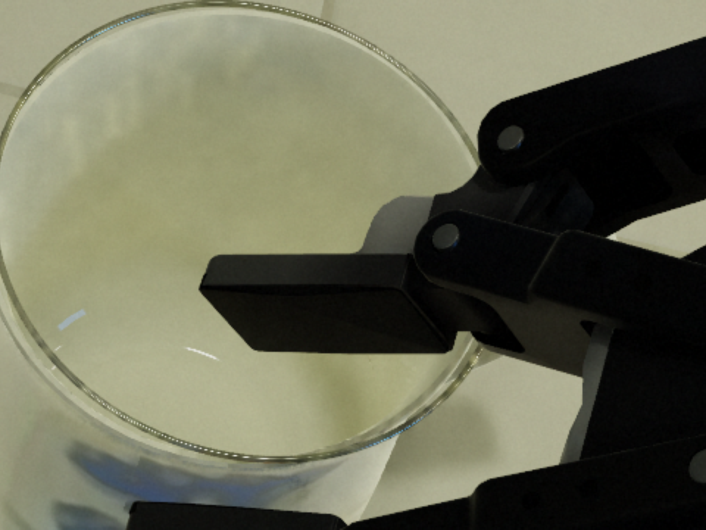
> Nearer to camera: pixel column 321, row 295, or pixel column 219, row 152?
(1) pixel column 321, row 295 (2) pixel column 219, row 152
1
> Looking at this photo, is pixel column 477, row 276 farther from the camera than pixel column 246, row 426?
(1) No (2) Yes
1
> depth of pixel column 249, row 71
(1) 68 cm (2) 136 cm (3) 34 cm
1
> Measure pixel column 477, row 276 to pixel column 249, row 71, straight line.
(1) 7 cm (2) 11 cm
2
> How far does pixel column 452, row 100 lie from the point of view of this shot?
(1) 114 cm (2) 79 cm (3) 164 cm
2
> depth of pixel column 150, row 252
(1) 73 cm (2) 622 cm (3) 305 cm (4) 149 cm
1
